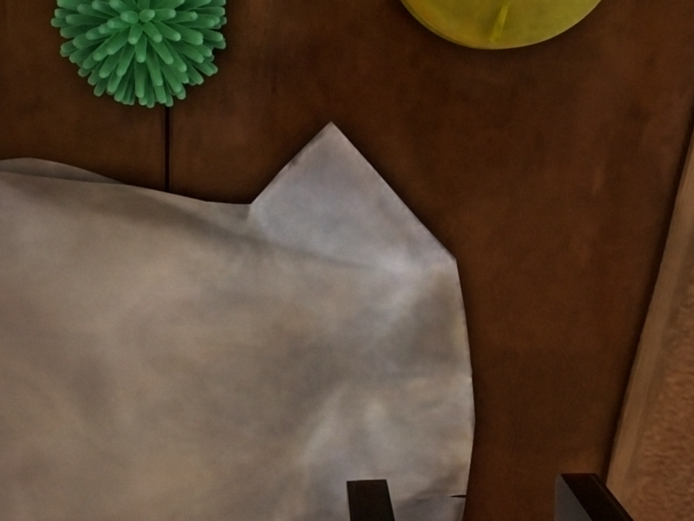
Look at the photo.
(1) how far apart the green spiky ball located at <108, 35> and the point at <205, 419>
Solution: roughly 0.11 m
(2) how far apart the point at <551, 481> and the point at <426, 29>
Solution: roughly 0.15 m
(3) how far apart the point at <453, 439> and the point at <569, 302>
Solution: roughly 0.05 m
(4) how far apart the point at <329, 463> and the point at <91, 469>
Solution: roughly 0.07 m
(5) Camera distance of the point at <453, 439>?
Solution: roughly 0.26 m
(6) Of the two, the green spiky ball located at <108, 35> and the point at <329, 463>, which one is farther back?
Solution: the point at <329, 463>
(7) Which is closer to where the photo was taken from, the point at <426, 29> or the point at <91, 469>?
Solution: the point at <426, 29>
